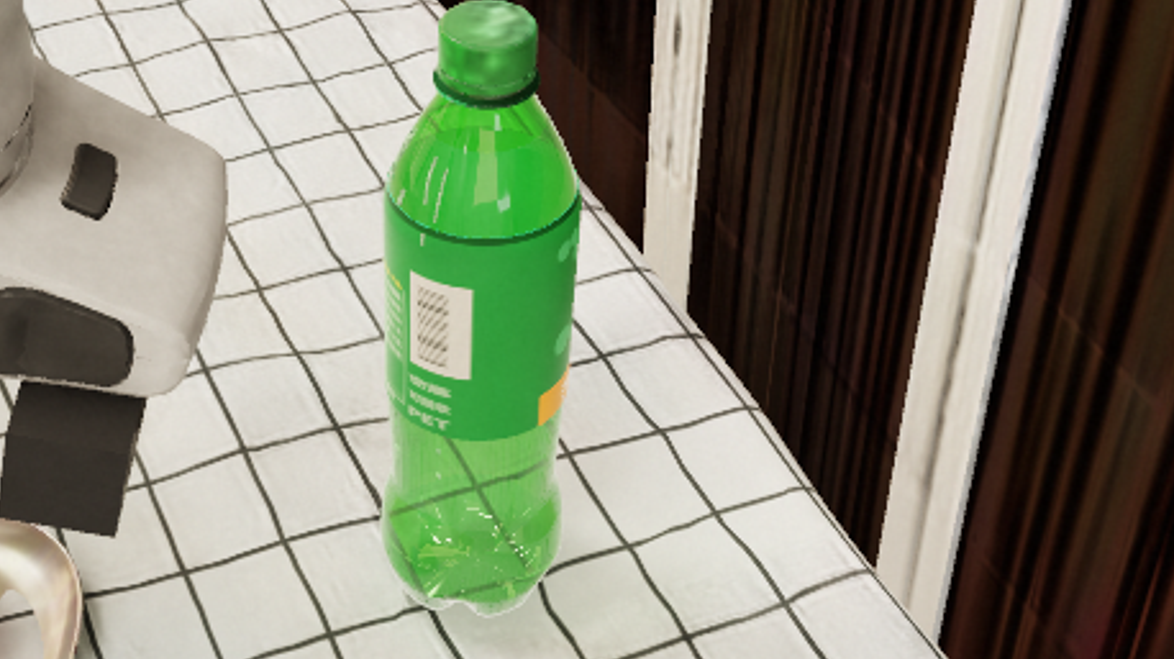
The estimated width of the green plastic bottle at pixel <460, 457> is 6.0 cm.
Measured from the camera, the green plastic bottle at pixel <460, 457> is 69.4 cm away.
